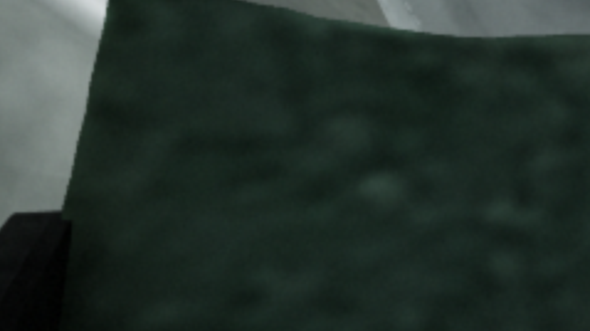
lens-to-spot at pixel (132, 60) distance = 11.1 cm
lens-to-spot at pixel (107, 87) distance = 10.9 cm
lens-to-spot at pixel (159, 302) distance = 9.8 cm
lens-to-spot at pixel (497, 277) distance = 10.3 cm
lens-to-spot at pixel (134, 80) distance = 11.0 cm
